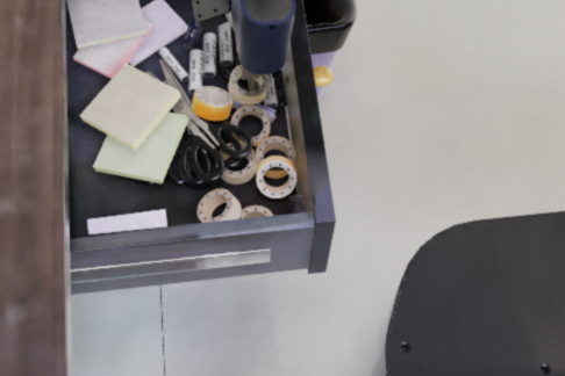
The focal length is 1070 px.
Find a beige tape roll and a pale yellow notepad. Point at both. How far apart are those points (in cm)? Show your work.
Beige tape roll: at (236, 95), depth ≈ 111.8 cm
Pale yellow notepad: at (134, 94), depth ≈ 111.1 cm
Offset across the image ≈ 10.5 cm
Depth offset = 111.8 - 111.1 = 0.7 cm
Distance = sqrt(offset across the image^2 + depth offset^2) = sqrt(10.5^2 + 0.7^2) = 10.5 cm
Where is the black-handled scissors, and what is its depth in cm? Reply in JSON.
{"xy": [213, 131], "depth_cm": 109.4}
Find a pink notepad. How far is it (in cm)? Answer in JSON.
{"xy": [100, 60], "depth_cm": 113.9}
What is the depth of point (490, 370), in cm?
121.3
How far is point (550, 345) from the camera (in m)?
1.233
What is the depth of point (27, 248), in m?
0.885
